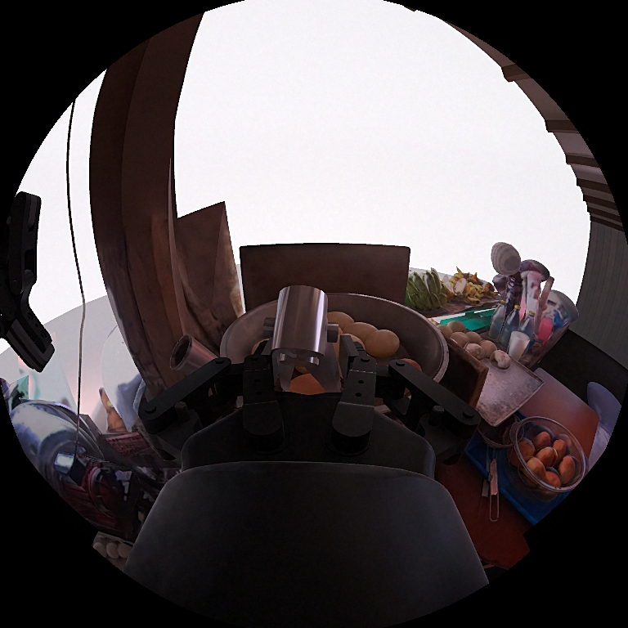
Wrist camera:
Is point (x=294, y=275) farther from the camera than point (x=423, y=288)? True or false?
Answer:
false
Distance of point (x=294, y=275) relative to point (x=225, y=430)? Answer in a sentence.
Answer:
The distance separating point (x=225, y=430) and point (x=294, y=275) is roughly 521 mm.
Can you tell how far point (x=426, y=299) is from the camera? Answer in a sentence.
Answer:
From where the picture was taken, point (x=426, y=299) is about 655 mm away.
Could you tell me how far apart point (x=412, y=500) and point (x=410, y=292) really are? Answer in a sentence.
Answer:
The segment joining point (x=412, y=500) and point (x=410, y=292) has a length of 728 mm.
